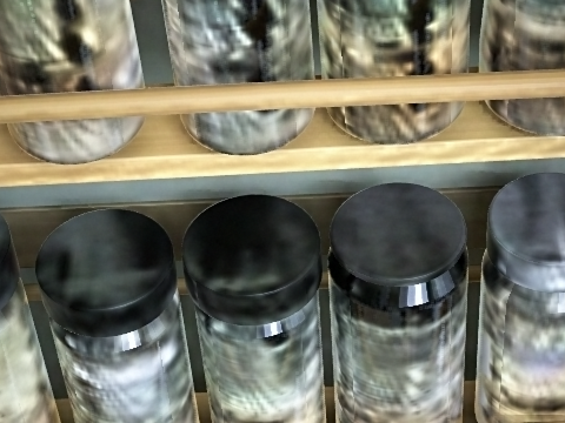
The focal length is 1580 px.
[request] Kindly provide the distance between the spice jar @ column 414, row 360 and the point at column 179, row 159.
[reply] 11.3 cm.
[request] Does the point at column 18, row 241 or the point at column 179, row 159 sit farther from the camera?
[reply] The point at column 18, row 241.
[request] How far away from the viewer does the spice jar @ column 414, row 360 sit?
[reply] 53.0 cm.
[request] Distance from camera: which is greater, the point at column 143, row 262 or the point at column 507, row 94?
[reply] The point at column 143, row 262.
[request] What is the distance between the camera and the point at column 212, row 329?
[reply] 52.8 cm.
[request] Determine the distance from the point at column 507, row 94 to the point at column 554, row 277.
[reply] 9.9 cm.
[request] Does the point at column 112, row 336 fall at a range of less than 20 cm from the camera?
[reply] No.
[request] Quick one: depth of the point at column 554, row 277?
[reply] 50.8 cm.
